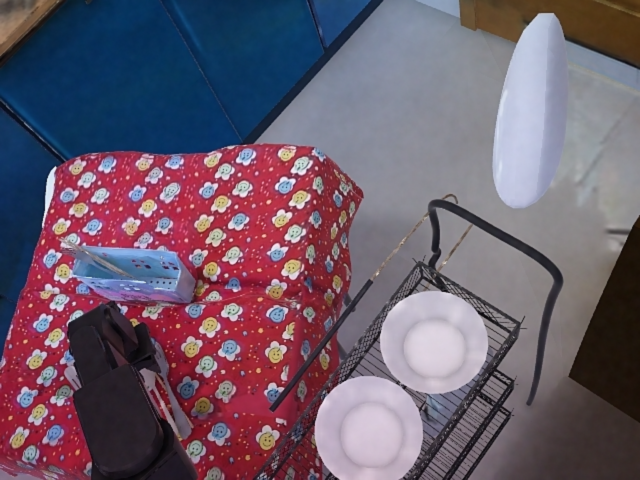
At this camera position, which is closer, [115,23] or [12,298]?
[115,23]

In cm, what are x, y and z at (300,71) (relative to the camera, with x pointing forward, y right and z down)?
(228.9, -6.7, -58.0)

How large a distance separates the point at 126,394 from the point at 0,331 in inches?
49.93

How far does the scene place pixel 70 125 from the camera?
1677 mm

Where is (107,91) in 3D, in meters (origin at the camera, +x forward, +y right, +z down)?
(1.700, -0.544, -0.380)

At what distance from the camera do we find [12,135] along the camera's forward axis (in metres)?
1.561

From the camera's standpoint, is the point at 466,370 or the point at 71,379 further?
the point at 71,379

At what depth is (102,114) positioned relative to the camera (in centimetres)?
173.1

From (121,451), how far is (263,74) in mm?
1597

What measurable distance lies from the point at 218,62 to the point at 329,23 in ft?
1.638

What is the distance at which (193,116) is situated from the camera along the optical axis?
1.991 metres

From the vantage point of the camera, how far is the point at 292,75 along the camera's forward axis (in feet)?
7.436

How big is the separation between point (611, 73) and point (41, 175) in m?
1.684

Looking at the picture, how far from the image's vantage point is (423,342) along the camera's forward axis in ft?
3.409

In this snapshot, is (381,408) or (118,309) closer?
(381,408)

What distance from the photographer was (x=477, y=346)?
3.256ft

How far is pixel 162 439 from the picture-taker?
2.517 ft
